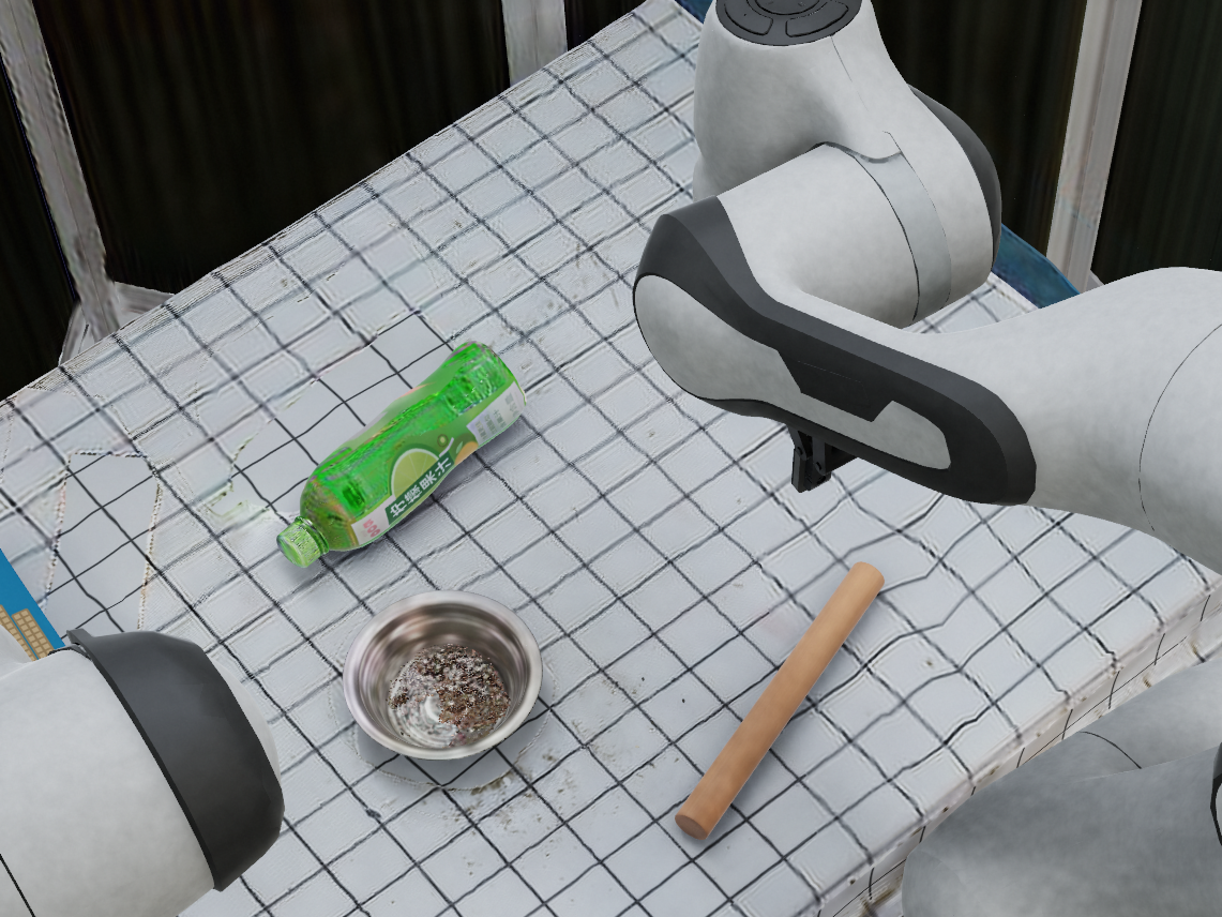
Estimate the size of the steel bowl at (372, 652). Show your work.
Physical span ≈ 13.5 cm
Edges: (342, 675), (542, 675)
Span in pixels = 542 - 342 = 200 px
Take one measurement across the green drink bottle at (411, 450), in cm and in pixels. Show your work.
Physical span ≈ 6.6 cm
Edges: (380, 412), (439, 484)
Span in pixels = √((439 - 380)² + (484 - 412)²) = 93 px
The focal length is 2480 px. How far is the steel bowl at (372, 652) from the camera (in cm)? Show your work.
Distance = focal length × physical span / span in pixels = 2480 × 13.5 / 200 = 167.4 cm
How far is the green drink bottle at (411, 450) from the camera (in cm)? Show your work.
Distance = focal length × physical span / span in pixels = 2480 × 6.6 / 93 = 176.0 cm
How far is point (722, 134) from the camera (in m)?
1.20
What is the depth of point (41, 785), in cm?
87.5
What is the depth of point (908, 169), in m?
1.15
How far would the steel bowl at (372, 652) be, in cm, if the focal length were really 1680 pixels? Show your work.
Distance = focal length × physical span / span in pixels = 1680 × 13.5 / 200 = 113.4 cm
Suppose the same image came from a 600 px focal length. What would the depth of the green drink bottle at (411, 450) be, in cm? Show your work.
Distance = focal length × physical span / span in pixels = 600 × 6.6 / 93 = 42.6 cm
